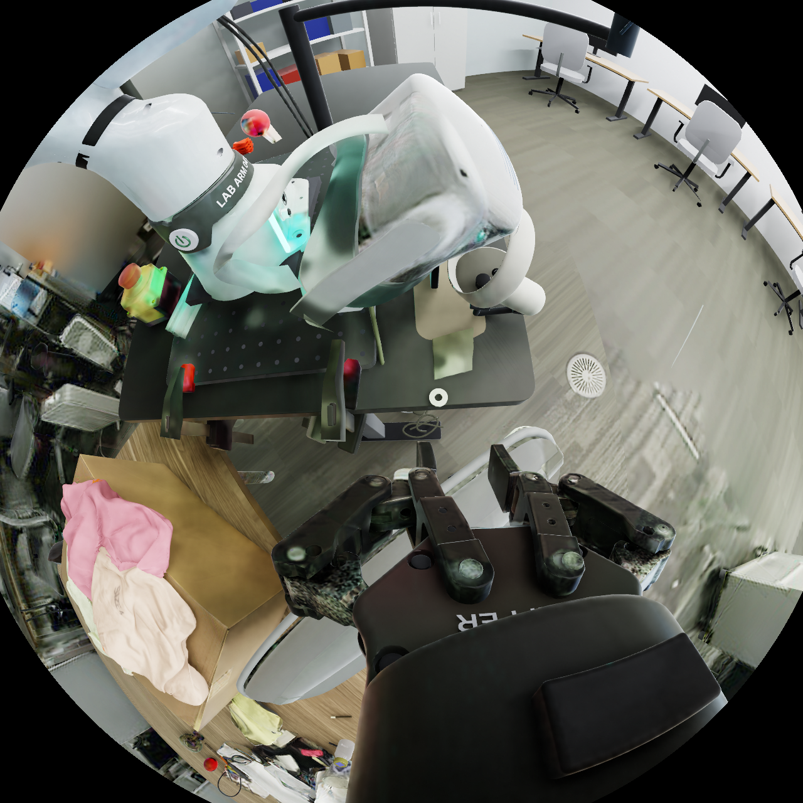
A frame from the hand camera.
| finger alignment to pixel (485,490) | Right 3.2 cm / down 5.2 cm. |
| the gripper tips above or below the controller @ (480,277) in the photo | Below. |
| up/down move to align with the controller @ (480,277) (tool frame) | Up 11.9 cm. |
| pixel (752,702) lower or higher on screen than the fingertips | Lower. |
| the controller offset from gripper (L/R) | Right 3.2 cm. |
